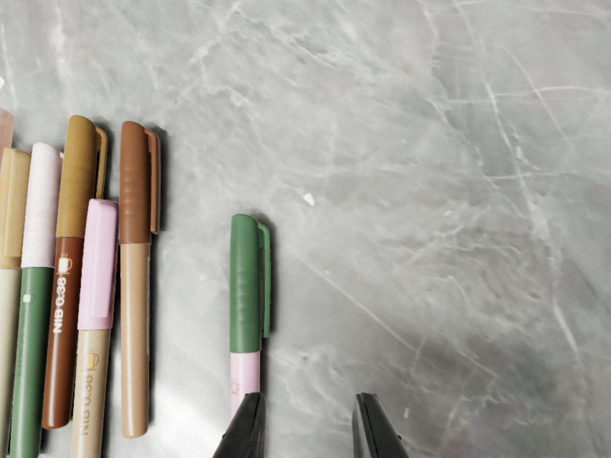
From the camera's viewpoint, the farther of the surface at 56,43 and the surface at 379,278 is the surface at 56,43.
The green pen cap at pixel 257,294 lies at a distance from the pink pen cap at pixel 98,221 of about 2.9 inches.
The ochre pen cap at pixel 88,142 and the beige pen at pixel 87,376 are 4.1 inches apart.
